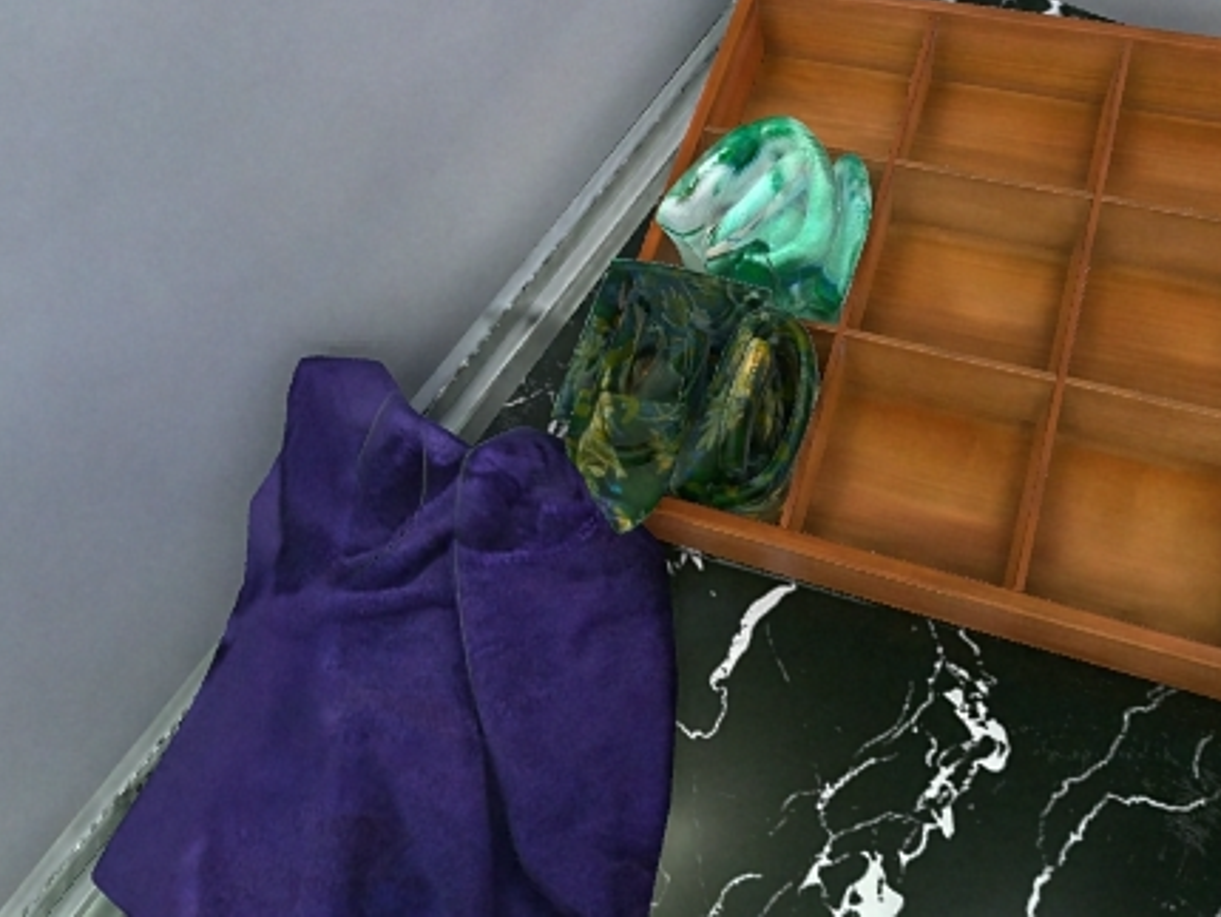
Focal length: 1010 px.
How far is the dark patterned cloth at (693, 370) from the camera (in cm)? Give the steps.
True size ≈ 9.2 cm
Opposite edges: (654, 507), (721, 278)
Apparent size = √((721 - 654)² + (507 - 278)²) = 239 px
Depth = focal length × true size / apparent size = 1010 × 9.2 / 239 = 38.9 cm
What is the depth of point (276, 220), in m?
0.385
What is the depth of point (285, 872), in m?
0.374
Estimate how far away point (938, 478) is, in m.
0.409
